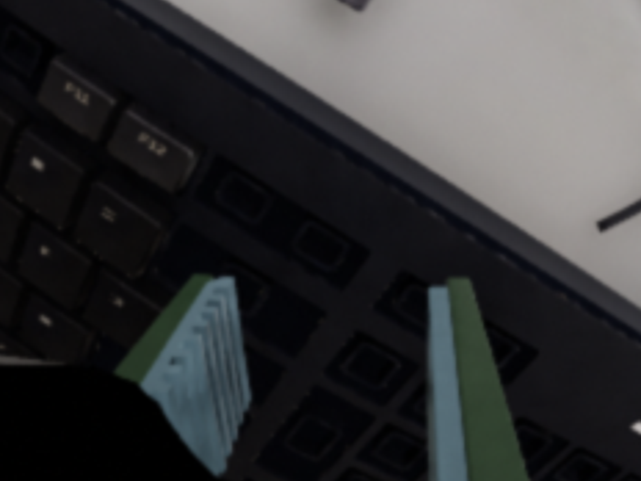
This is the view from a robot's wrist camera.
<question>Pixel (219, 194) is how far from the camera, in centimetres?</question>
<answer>12.7 cm</answer>
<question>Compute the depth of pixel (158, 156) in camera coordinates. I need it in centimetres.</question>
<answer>12.1 cm</answer>
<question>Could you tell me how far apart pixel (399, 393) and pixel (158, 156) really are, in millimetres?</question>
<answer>73 mm</answer>
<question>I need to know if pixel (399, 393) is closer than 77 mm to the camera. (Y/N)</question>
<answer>N</answer>
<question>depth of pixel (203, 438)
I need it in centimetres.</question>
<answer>8.5 cm</answer>
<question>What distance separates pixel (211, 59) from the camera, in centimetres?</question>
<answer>11.5 cm</answer>
